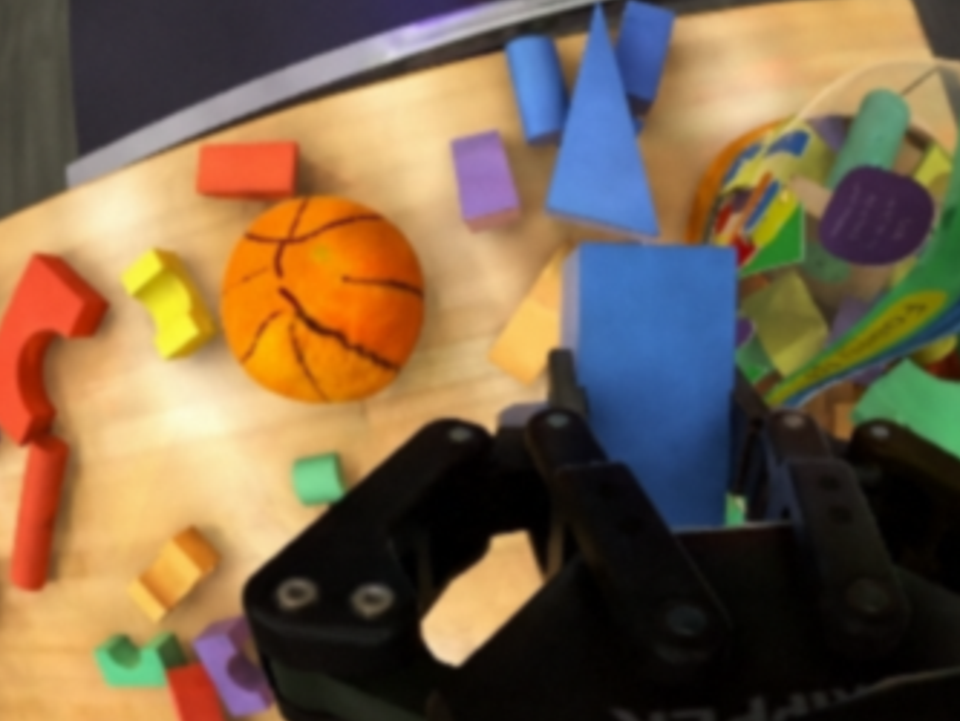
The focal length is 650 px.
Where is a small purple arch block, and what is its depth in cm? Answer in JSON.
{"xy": [220, 658], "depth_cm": 41.6}
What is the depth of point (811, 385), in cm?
26.0
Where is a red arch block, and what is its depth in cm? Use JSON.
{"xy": [7, 364], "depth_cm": 42.1}
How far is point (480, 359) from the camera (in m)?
0.47
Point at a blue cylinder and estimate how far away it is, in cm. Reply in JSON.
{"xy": [537, 59], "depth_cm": 43.7}
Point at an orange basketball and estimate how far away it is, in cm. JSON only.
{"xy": [307, 318], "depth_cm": 35.5}
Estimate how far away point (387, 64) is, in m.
0.56
